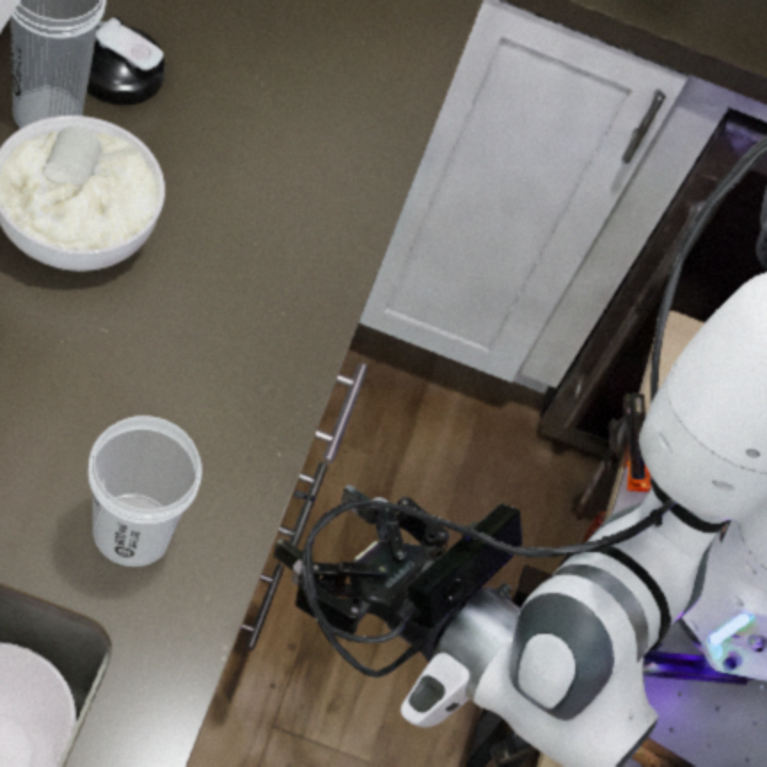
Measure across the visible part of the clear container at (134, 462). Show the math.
Actual size ≈ 8.6 cm
Edge pixels: (92, 490), (197, 490)
Apparent size = 197 − 92 = 105 px
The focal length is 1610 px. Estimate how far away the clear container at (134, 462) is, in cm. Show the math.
Depth = focal length × actual size / apparent size = 1610 × 8.6 / 105 = 131.9 cm
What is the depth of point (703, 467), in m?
1.073
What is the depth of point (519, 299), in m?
2.416
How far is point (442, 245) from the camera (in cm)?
237.8
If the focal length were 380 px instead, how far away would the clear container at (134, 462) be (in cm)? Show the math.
Depth = focal length × actual size / apparent size = 380 × 8.6 / 105 = 31.1 cm
